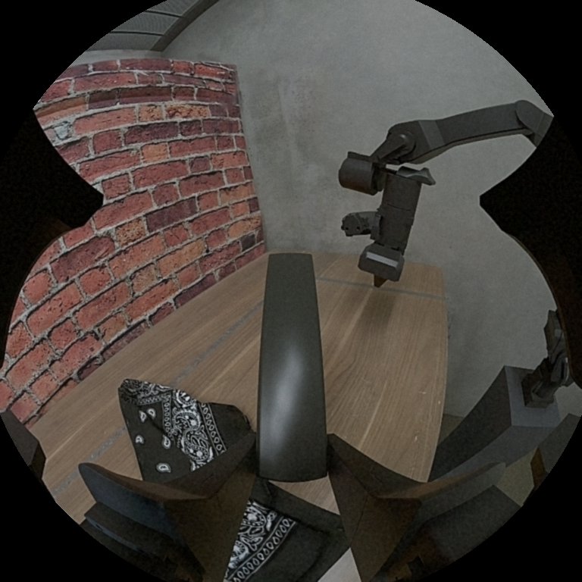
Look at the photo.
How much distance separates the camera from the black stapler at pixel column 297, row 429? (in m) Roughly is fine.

0.08

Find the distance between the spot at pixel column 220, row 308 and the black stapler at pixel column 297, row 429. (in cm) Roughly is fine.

57

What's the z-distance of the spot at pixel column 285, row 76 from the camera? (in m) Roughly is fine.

0.56

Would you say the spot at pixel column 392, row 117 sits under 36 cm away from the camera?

no

